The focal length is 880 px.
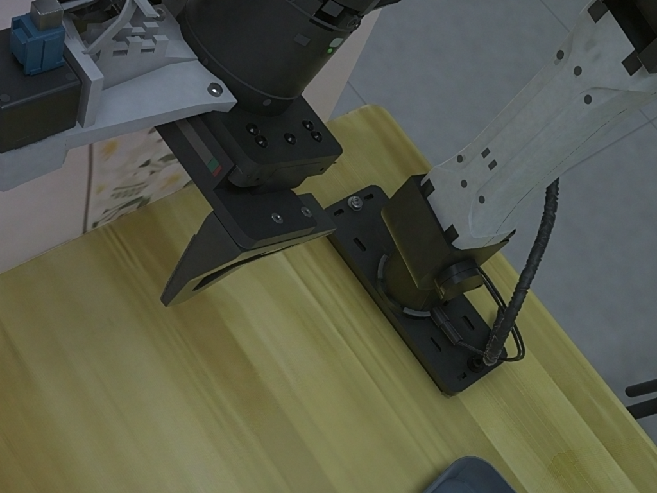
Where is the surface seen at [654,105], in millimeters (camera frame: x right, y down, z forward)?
(764, -330, 2055)

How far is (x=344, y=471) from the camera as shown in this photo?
0.698 m

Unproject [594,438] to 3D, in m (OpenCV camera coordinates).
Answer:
(0.232, 0.167, 0.766)

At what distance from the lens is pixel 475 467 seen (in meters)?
0.693

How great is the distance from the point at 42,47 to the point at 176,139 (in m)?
0.078

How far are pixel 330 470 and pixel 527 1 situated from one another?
1.682m

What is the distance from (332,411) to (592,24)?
1.213 feet

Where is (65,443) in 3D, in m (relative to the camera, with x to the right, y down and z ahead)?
(-0.196, 0.147, 0.655)

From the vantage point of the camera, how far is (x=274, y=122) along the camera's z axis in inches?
13.68

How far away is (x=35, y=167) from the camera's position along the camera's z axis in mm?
298

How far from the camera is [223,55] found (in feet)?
1.064

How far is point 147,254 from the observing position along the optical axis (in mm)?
743

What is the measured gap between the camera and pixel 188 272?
1.180ft

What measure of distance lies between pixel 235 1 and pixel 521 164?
0.974ft

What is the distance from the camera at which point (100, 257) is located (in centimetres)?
73.2

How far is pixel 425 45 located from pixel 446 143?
10.36 inches

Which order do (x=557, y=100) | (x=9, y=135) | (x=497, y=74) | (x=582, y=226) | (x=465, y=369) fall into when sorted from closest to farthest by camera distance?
(x=9, y=135) < (x=557, y=100) < (x=465, y=369) < (x=582, y=226) < (x=497, y=74)

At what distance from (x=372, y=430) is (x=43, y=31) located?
52.1 cm

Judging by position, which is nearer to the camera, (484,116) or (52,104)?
(52,104)

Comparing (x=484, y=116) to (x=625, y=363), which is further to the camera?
(x=484, y=116)

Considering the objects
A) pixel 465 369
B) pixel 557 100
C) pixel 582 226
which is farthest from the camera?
pixel 582 226

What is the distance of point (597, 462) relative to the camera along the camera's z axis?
29.77 inches

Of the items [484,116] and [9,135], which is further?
[484,116]
